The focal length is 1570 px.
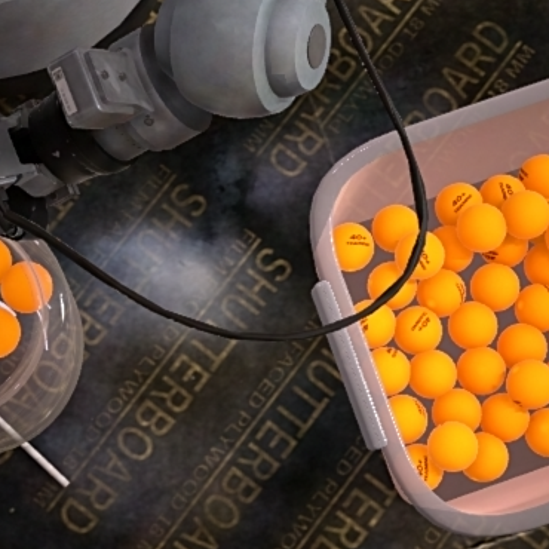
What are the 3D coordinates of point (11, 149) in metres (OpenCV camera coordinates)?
(-0.164, -0.078, 0.964)

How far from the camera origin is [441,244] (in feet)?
4.35

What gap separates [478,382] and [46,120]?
1.665 feet

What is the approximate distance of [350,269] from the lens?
1.34 meters

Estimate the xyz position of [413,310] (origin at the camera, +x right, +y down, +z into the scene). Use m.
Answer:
(0.117, 0.031, 1.333)

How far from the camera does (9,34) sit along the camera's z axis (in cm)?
117.3

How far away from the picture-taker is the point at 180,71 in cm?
92.1

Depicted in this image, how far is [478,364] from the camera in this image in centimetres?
132.3

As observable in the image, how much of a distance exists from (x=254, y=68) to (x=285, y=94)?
3.2 centimetres

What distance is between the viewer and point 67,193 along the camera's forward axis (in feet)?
3.26

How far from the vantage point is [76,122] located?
89.3cm

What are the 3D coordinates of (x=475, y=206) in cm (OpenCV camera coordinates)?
(16.8, -5.7, 132.3)

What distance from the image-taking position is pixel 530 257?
135.1 cm

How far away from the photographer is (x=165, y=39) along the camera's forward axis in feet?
3.05

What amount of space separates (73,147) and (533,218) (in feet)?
1.60
